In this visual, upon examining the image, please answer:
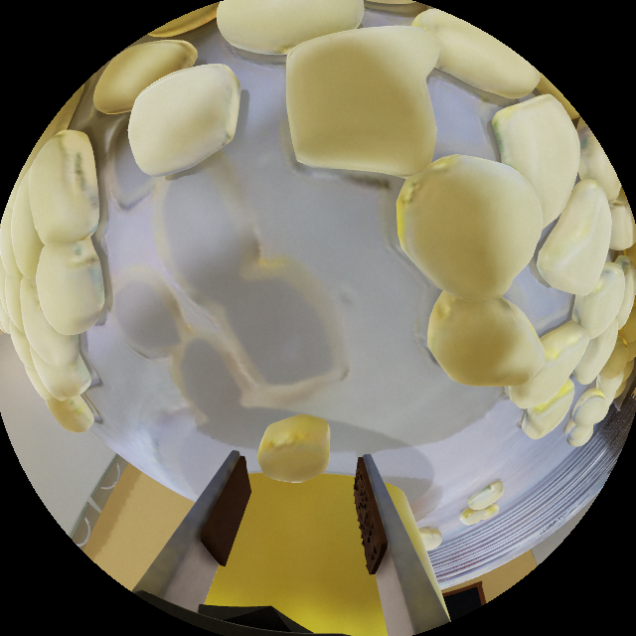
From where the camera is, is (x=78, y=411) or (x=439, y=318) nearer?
(x=439, y=318)

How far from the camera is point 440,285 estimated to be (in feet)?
0.20

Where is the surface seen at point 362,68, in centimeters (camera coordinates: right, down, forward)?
(1.1, -6.2, 3.1)

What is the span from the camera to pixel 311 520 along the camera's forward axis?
0.09 meters

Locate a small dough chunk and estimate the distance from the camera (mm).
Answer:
(197, 104), 36 mm

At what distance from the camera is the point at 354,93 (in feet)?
0.12

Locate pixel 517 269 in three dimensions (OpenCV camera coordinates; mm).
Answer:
(63, -15, 52)

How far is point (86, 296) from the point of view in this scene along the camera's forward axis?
0.06 m

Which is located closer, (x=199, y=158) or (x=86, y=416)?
(x=199, y=158)

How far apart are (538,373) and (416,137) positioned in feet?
0.36

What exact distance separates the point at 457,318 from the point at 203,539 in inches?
4.10

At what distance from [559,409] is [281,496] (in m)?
0.19

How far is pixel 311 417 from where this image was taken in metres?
0.09

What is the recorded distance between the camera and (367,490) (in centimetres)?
6.4

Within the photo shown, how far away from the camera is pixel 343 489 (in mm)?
109

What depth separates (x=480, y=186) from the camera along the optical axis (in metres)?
0.04

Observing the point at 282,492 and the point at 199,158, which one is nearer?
the point at 199,158

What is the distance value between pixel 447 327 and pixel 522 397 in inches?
2.99
